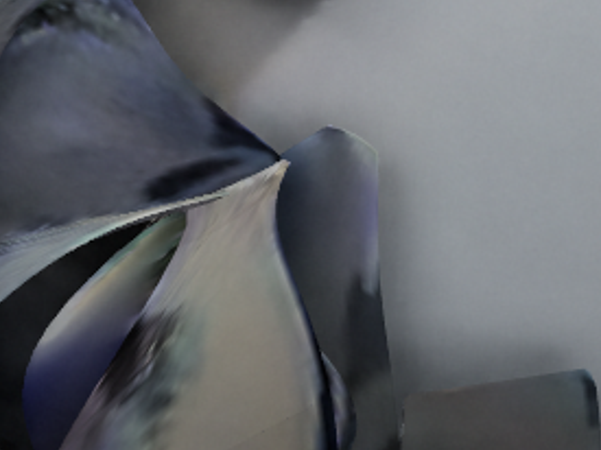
**Please report the distance between the lens and the spot at pixel (27, 129).
1) 18.0 inches
2) 8.2 inches**
2

**What's the distance from my viewpoint to the spot at pixel (488, 73)?
1) 15.7 inches
2) 8.7 inches
3) 4.8 inches
4) 28.5 inches**
2

**distance camera the spot at pixel (180, 36)
1) 14.5 inches
2) 8.9 inches**
2

